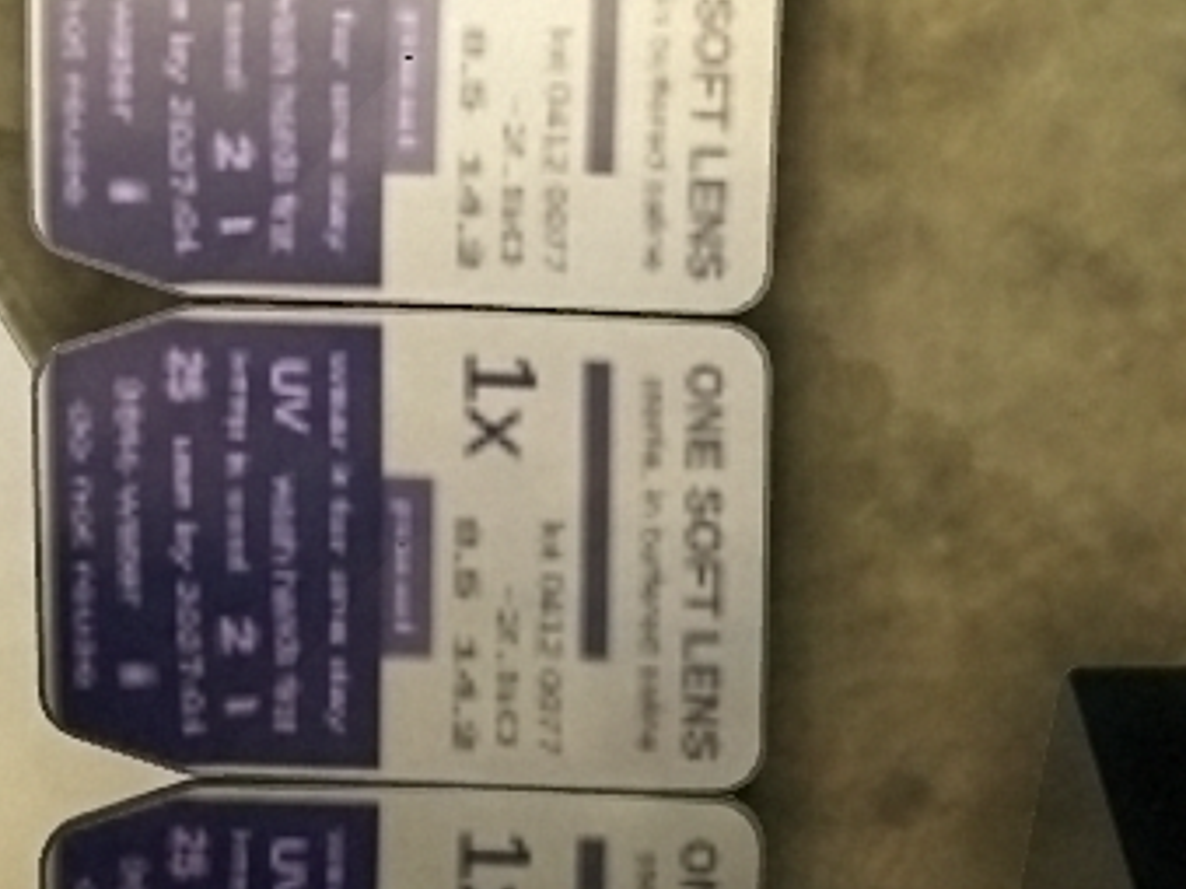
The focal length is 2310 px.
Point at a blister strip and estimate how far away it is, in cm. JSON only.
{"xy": [215, 477], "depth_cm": 14.0}
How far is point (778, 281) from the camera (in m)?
0.146
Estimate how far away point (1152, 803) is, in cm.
10.1
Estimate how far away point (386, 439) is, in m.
0.139
